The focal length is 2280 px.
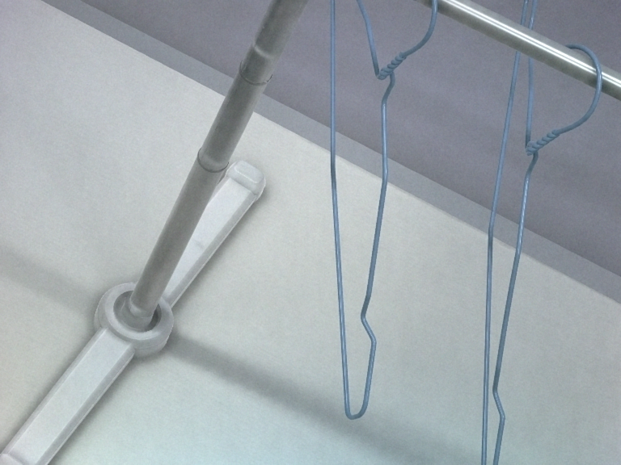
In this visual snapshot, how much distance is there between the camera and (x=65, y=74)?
195.3cm

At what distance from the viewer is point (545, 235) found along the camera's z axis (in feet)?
6.551

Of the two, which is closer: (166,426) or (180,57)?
(166,426)

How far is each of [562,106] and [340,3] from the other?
201 millimetres

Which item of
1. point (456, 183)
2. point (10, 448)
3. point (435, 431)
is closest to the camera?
point (10, 448)

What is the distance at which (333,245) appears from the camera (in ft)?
6.331

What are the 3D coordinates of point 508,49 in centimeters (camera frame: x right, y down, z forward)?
(16.0, -14.8, 184.2)

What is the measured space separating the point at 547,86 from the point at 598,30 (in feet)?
0.286

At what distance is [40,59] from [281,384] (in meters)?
0.361

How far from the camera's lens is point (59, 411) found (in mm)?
1748

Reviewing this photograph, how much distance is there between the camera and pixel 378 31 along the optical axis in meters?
1.886

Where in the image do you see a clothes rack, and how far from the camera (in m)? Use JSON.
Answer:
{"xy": [145, 331], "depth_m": 1.809}

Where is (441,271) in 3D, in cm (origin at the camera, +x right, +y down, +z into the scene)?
(11.2, 3.3, 194.5)

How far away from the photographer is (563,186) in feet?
6.362

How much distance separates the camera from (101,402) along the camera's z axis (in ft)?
5.855

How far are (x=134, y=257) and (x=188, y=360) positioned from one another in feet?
0.336

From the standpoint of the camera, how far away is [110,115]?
1941 mm

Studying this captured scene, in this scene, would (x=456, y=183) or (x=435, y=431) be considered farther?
(x=456, y=183)

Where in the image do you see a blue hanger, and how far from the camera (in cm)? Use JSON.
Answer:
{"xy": [530, 148], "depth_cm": 146.3}
